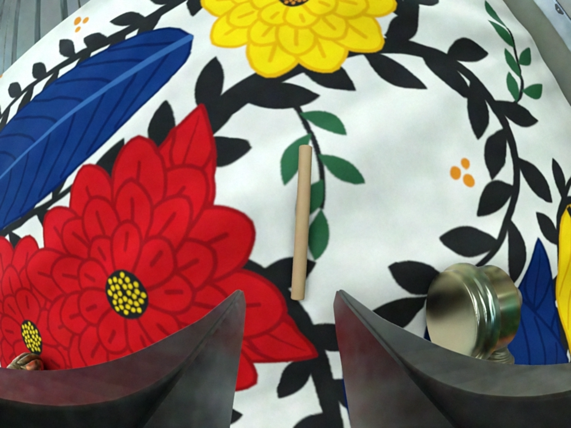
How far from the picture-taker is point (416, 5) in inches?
6.78

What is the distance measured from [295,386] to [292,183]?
0.125 metres

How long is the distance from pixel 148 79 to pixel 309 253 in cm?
16.4

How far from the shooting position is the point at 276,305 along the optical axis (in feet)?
0.553

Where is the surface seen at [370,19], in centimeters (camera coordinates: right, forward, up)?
(6.1, 17.6, 14.0)

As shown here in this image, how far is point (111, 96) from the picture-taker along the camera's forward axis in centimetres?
18.2

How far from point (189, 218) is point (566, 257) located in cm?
28.0

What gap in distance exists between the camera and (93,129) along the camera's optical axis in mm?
180

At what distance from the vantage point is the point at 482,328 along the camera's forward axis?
11.0 centimetres

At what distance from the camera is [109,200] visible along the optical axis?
0.177 m

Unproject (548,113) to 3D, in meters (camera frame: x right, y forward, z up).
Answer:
(0.221, 0.170, 0.084)

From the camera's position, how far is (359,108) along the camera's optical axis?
0.175 meters

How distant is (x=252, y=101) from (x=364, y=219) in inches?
3.95

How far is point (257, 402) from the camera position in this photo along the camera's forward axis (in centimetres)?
16.4
